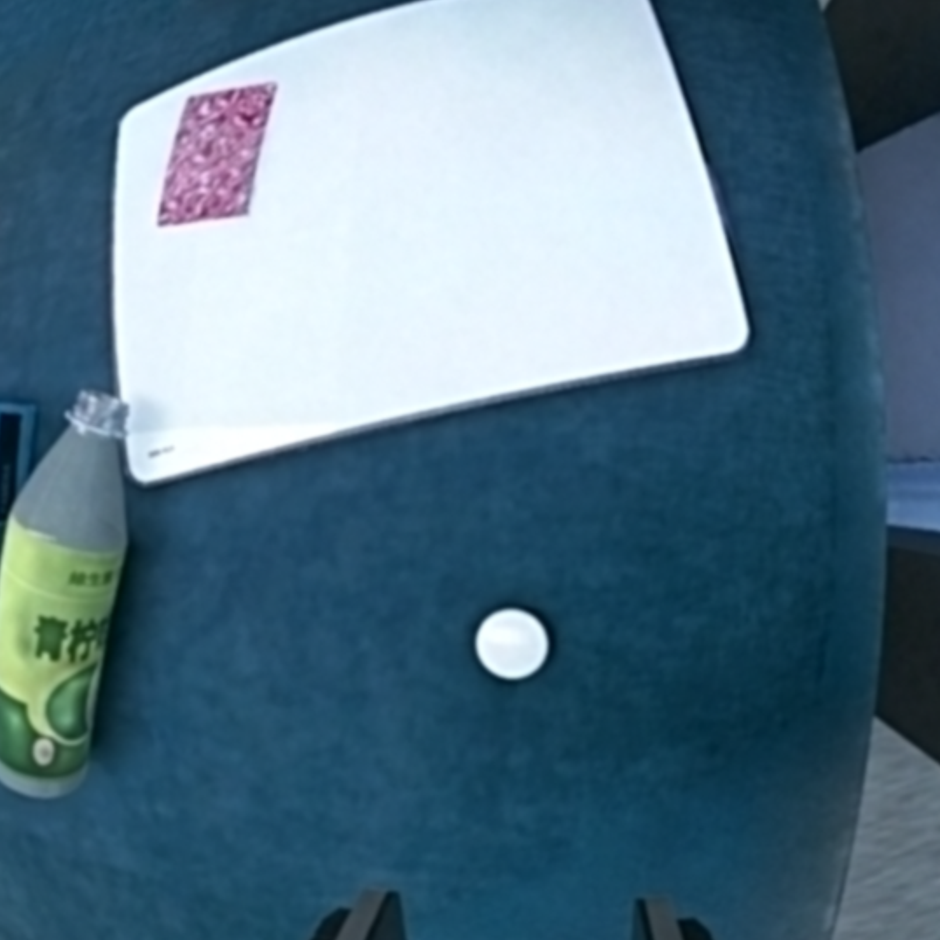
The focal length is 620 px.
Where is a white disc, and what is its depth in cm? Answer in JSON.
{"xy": [525, 636], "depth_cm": 24.4}
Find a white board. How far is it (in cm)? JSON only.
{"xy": [407, 210], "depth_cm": 24.4}
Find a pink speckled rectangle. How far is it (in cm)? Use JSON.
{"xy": [219, 165], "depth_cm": 24.2}
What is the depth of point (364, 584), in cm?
25.5
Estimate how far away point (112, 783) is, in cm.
25.9
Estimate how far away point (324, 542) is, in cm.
25.5
